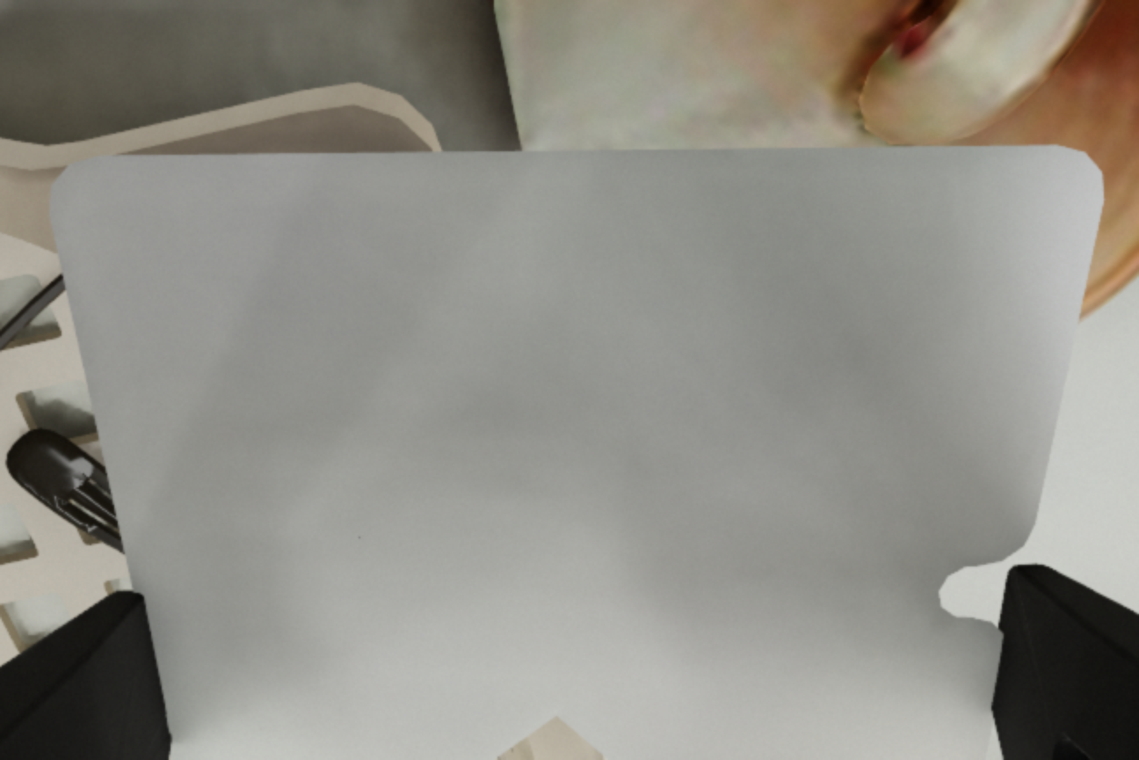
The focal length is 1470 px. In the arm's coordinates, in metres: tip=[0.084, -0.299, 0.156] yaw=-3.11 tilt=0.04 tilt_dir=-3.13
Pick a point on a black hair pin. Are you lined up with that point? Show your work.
Black hair pin: pixel (34, 310)
Going straight down, the gripper lands at: (543, 313)
Gap right in the image ≈ -0.057 m
Gap up in the image ≈ 0.005 m
Image right, in the arm's axes = (cos(yaw), sin(yaw)) = (cos(-3.11), sin(-3.11)) = (-1.000, -0.032)
Image up, in the arm's axes = (-sin(yaw), cos(yaw)) = (0.032, -1.000)
Move = gap right * image right + gap up * image up = -0.057 * (-1.000, -0.032) + 0.005 * (0.032, -1.000) = (0.057, -0.003) m
Target = tip + move = (0.084, -0.299) + (0.057, -0.003) = (0.141, -0.302) m
Length of the move = sqrt(0.057^2 + (-0.003)^2) = 0.057 m
Lined up (within 0.02 m)? 0.057 >= 0.02, so no
